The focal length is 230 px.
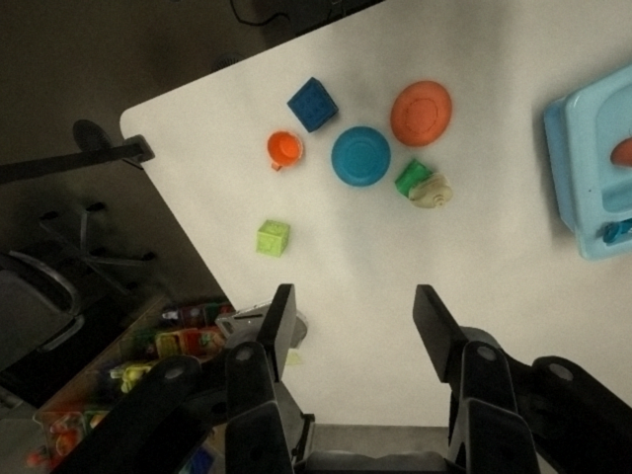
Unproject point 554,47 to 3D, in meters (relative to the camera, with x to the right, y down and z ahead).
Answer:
(0.337, -0.266, 0.289)

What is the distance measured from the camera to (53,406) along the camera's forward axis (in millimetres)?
1236

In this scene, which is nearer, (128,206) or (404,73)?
(404,73)

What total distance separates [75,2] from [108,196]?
0.87m

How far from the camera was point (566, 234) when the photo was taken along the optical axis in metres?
0.40

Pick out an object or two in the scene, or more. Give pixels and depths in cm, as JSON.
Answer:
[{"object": "blue dish", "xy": [363, 152], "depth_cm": 37.3}, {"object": "orange plate", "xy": [423, 118], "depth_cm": 36.0}, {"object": "chair", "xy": [15, 317], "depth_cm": 120.1}, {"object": "green block", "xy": [422, 172], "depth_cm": 36.0}, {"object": "dark blue block", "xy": [315, 99], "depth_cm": 34.8}]

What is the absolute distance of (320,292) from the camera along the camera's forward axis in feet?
2.00

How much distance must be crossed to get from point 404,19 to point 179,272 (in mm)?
1799

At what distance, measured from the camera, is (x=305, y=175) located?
18.20 inches

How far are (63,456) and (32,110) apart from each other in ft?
5.54

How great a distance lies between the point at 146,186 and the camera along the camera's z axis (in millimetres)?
1379

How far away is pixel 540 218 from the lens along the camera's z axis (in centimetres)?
39.7

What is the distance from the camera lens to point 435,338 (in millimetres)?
88

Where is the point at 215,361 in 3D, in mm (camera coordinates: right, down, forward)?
(-32, 41, 79)

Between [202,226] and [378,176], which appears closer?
[378,176]

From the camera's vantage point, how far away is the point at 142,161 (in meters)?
0.53

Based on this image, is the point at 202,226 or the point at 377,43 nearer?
the point at 377,43

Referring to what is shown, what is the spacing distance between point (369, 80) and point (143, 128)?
446mm
